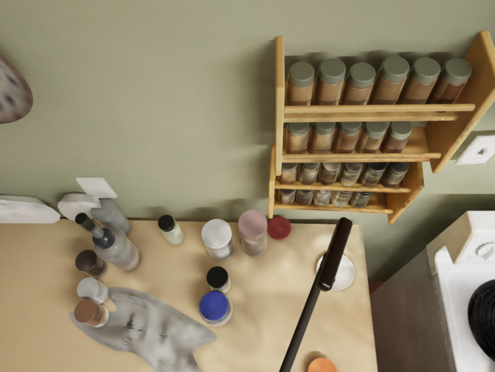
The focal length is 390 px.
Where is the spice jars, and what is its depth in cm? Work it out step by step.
Location: (389, 81)
Edge pixels: (345, 81), (467, 79)
Apparent span = sqrt((467 - 345)**2 + (81 - 79)**2) = 122 px
Physical span ~ 17.6 cm
Distance from the camera = focal length * physical span / apparent span = 390 * 17.6 / 122 = 56.3 cm
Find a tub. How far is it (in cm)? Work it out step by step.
Location: (216, 301)
Edge pixels: (203, 295), (228, 320)
Apparent span = sqrt((228 - 203)**2 + (320 - 295)**2) = 35 px
Physical span ~ 10.0 cm
Distance from the camera = focal length * physical span / apparent span = 390 * 10.0 / 35 = 111.4 cm
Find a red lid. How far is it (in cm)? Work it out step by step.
Location: (281, 228)
Edge pixels: (278, 216), (278, 240)
Apparent span = 240 - 216 = 24 px
Physical span ~ 7.5 cm
Distance from the camera = focal length * physical span / apparent span = 390 * 7.5 / 24 = 121.9 cm
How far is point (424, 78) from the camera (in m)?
0.58
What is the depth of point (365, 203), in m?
1.01
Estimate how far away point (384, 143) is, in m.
0.75
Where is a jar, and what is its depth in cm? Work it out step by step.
Location: (218, 241)
Edge pixels: (205, 245), (232, 233)
Apparent span = sqrt((232 - 205)**2 + (245 - 233)**2) = 30 px
Physical span ~ 8.2 cm
Distance from the camera = focal length * physical span / apparent span = 390 * 8.2 / 30 = 106.6 cm
